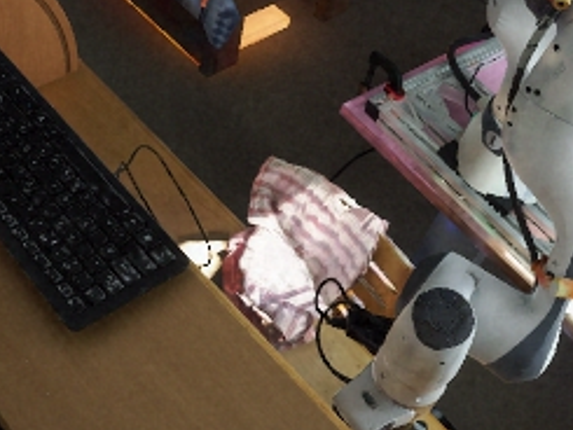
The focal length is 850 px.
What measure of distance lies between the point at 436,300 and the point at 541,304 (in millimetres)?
129

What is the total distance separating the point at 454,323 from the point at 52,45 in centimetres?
90.7

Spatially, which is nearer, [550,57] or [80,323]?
[80,323]

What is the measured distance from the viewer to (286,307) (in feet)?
4.253

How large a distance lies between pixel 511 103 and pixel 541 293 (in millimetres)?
215

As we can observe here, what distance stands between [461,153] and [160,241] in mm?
816

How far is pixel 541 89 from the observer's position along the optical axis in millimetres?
881

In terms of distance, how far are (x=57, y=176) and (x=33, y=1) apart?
0.624 meters

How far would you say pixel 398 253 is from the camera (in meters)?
1.364

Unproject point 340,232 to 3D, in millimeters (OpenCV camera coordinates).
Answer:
(90, 29, 1421)

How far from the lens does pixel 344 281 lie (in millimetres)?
1419

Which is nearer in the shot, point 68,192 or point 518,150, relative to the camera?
point 68,192

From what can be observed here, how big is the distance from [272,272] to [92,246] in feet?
1.781

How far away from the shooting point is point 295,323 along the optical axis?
127.2 centimetres

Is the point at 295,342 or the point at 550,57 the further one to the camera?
the point at 295,342

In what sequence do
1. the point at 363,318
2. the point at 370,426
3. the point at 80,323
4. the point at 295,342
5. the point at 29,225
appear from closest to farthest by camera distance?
1. the point at 80,323
2. the point at 29,225
3. the point at 370,426
4. the point at 363,318
5. the point at 295,342

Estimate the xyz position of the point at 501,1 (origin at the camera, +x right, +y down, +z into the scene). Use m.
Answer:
(0.319, -0.316, 1.232)

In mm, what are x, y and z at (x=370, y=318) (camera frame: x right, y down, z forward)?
(105, 129, 1069)

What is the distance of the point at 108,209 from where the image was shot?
2.751 ft

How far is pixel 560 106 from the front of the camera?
0.869 metres

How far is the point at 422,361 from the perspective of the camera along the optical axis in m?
0.916

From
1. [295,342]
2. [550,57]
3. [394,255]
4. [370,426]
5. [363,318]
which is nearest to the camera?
[550,57]

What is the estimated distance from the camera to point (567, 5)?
2.916 feet
